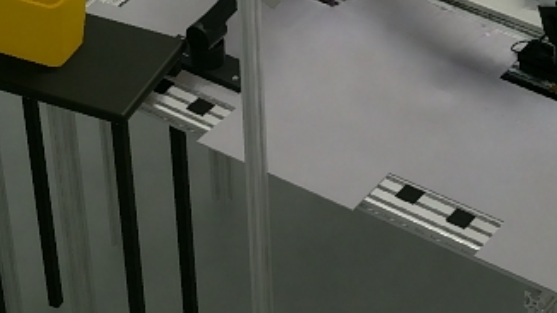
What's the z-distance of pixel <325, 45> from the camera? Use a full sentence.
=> Relative to the camera, pixel <325, 45> sits at a depth of 4.10 m.
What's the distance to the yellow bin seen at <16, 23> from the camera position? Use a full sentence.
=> The z-distance from the camera to the yellow bin seen at <16, 23> is 3.90 m.
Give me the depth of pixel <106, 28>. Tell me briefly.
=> Pixel <106, 28> lies at roughly 4.04 m from the camera.
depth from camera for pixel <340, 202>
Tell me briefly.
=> The camera is separated from pixel <340, 202> by 3.74 m.
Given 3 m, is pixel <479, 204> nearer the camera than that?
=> no
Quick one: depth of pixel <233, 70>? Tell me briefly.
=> The distance from the camera to pixel <233, 70> is 4.01 m.
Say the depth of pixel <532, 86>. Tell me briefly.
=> By my estimate, pixel <532, 86> is 4.01 m from the camera.
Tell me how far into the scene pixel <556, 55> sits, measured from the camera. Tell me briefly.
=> The range from the camera to pixel <556, 55> is 3.96 m.
